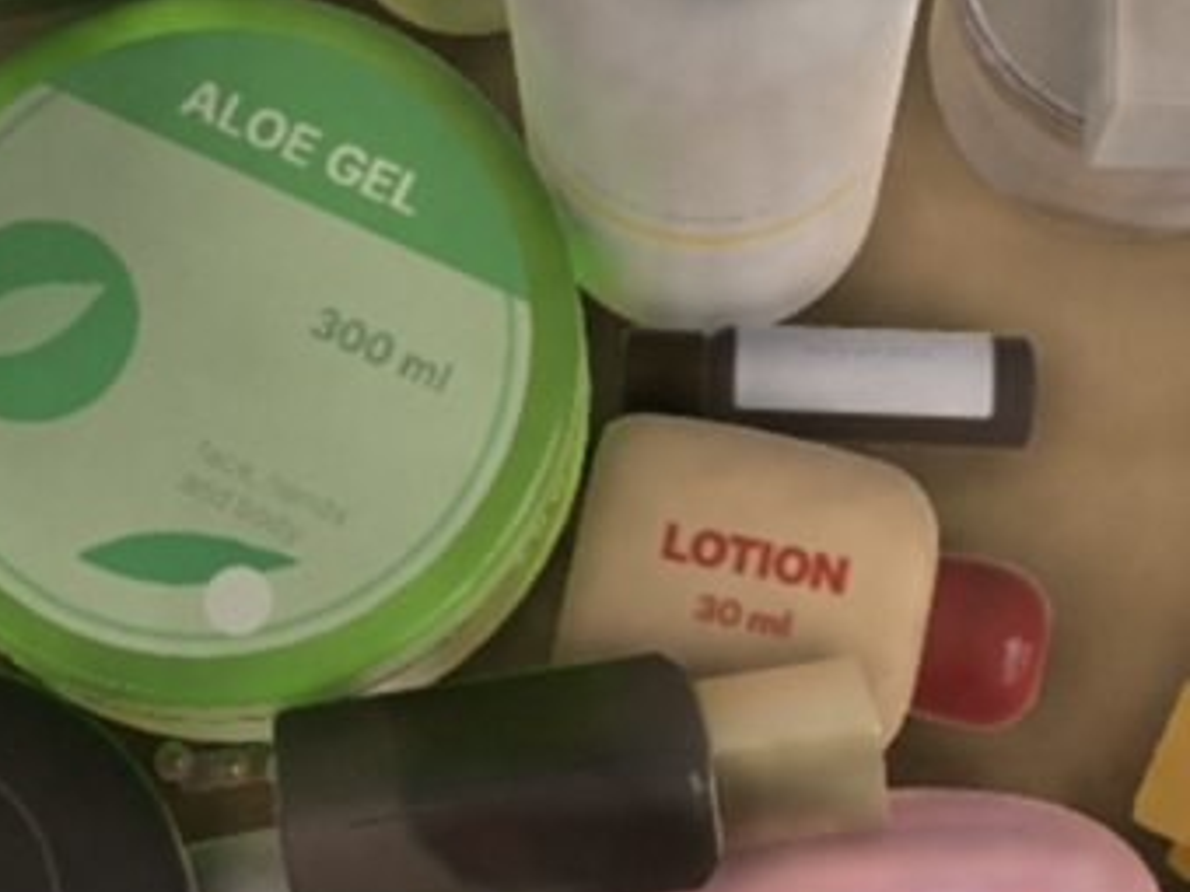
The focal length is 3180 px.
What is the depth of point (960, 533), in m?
0.447
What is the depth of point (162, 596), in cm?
41.4
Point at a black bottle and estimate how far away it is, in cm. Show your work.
Position in the image: (397, 844)
Opposite edges: (277, 832), (713, 765)
Apparent size = sqrt((713 - 277)**2 + (832 - 765)**2) = 441 px
True size ~ 5.5 cm
Depth = focal length * true size / apparent size = 3180 * 5.5 / 441 = 39.7 cm
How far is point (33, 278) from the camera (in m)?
0.427
